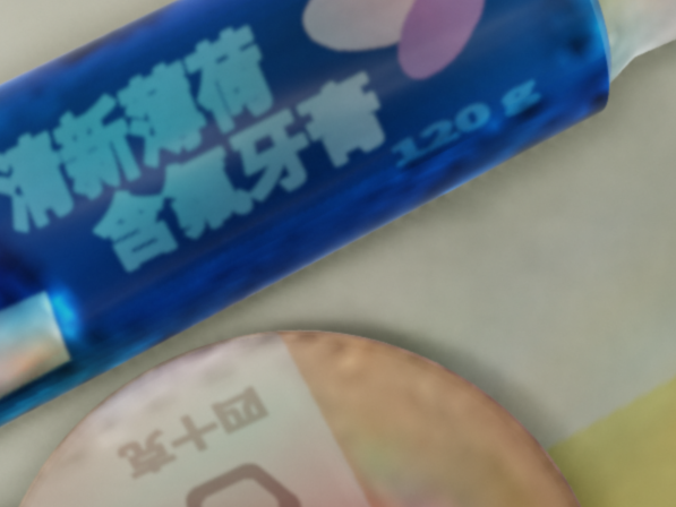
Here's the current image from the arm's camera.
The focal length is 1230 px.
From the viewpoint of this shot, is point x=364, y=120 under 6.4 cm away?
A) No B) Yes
A)
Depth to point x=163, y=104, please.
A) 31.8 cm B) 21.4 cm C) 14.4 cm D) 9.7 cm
C)
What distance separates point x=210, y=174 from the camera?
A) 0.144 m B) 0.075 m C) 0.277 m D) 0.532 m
A)
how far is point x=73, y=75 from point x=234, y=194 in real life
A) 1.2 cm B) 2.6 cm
B)
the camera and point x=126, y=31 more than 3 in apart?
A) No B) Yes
B)
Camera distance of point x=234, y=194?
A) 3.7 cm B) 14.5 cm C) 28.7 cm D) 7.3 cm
B)
